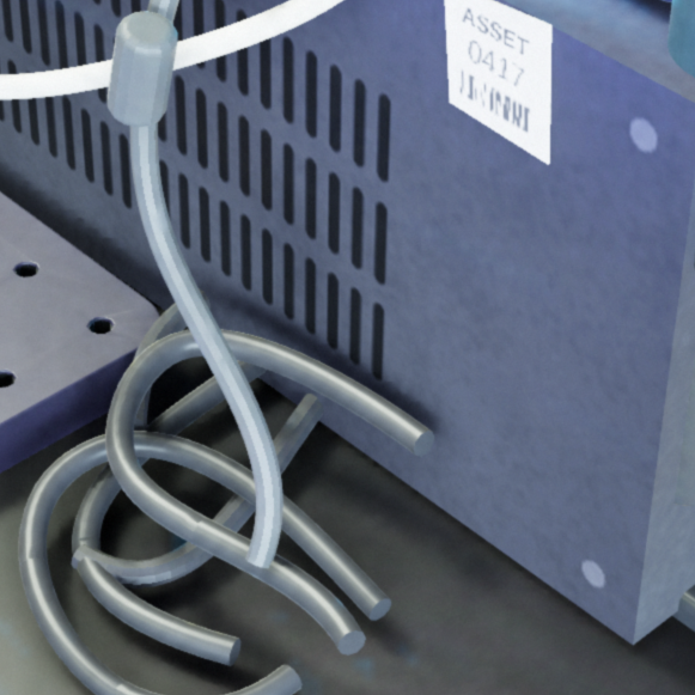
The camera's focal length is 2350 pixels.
**From the camera's viewpoint, is the spot at pixel (274, 272) closer in than the spot at pixel (577, 302)?**
no

**Could you estimate how far the spot at pixel (279, 49) is from the camera (cm)?**
43.7

**Would you say the spot at pixel (479, 373) sits under 20 cm away from the camera?**
no

